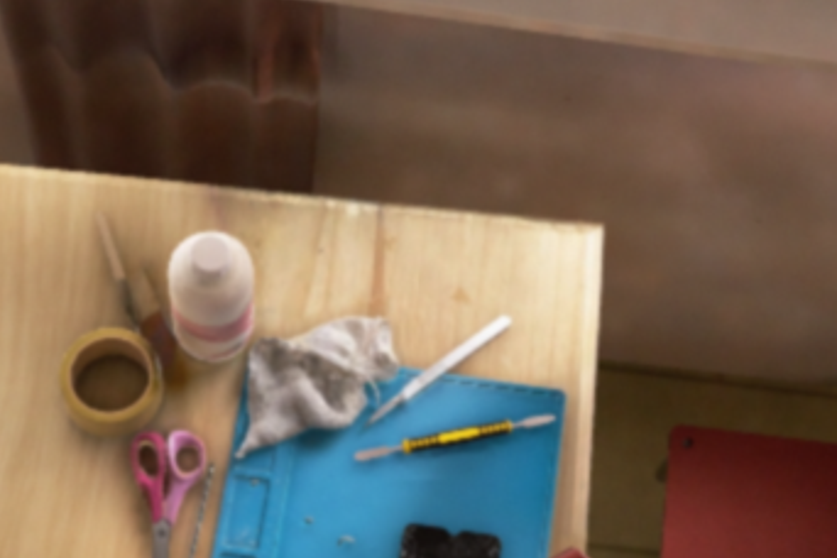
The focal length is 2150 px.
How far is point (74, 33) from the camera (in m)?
1.71
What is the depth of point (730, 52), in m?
1.72
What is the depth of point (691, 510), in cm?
222.1
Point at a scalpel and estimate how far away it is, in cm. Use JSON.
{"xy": [488, 334], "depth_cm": 164.1}
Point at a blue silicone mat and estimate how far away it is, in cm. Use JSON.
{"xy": [453, 480], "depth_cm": 159.5}
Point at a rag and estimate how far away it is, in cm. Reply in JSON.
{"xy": [282, 375], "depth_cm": 158.7}
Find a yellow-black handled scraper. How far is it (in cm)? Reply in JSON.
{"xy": [485, 431], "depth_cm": 160.5}
